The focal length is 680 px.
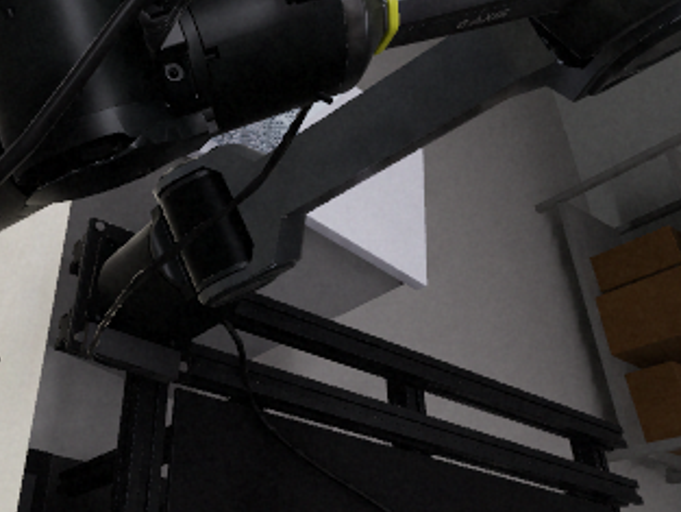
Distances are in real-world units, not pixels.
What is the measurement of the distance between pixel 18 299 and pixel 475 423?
1796mm

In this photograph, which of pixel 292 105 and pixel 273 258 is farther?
pixel 273 258

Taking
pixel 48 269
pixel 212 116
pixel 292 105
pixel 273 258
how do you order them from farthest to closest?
pixel 48 269
pixel 273 258
pixel 292 105
pixel 212 116

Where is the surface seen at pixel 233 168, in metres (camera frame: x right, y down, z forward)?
(-0.071, -0.058, 0.447)

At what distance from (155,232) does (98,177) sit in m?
0.293

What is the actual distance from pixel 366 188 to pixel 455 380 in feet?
0.991

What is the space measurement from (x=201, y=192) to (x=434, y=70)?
0.169 m

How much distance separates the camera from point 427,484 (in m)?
0.772

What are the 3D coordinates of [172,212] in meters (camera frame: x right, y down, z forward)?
(-0.116, -0.030, 0.461)

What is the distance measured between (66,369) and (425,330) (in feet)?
3.853

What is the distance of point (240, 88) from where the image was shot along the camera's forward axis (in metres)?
0.209

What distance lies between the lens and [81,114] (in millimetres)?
181

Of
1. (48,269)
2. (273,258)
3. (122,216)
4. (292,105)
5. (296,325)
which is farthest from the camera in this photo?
(122,216)

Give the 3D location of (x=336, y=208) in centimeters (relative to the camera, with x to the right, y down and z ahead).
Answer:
(-0.9, -6.6, 93.7)

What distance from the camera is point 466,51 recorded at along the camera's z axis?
38.5cm

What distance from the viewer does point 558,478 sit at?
90.0 centimetres

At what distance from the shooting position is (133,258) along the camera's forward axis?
0.492 meters

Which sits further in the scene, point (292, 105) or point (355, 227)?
point (355, 227)

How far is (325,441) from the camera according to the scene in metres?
0.695

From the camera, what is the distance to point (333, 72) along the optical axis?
22.7 cm

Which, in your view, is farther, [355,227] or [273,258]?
[355,227]

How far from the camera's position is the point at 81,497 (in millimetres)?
987
